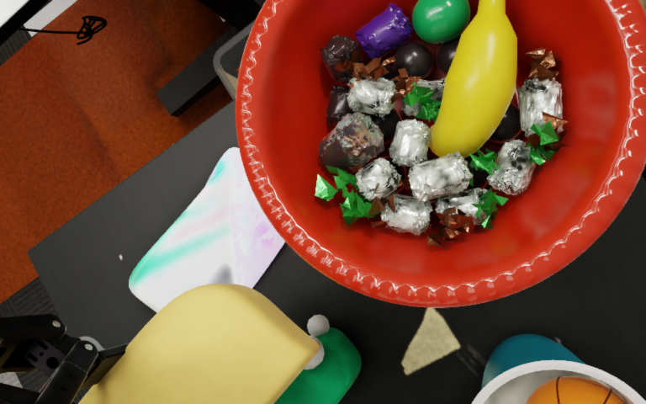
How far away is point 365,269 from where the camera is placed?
223mm

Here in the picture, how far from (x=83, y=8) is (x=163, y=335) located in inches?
53.56

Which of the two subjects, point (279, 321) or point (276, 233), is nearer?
point (279, 321)

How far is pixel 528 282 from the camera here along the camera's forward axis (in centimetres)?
20.5

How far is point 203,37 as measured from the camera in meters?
1.264

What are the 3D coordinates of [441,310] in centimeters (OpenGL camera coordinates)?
(9.3, -8.5, -39.6)

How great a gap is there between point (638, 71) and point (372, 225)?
0.125 metres

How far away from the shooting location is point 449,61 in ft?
0.799

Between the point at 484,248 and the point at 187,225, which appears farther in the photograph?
the point at 187,225

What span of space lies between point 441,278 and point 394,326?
0.202m

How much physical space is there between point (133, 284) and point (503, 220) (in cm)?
31.0

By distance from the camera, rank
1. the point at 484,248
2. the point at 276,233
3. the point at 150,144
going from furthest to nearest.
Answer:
the point at 150,144, the point at 276,233, the point at 484,248

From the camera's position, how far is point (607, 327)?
0.365 meters

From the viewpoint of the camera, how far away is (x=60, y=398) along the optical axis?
20.7cm

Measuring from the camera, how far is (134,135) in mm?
1323

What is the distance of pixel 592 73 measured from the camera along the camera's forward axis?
0.214 metres

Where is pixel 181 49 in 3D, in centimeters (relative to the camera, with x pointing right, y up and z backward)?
(-35.9, 38.7, -128.2)
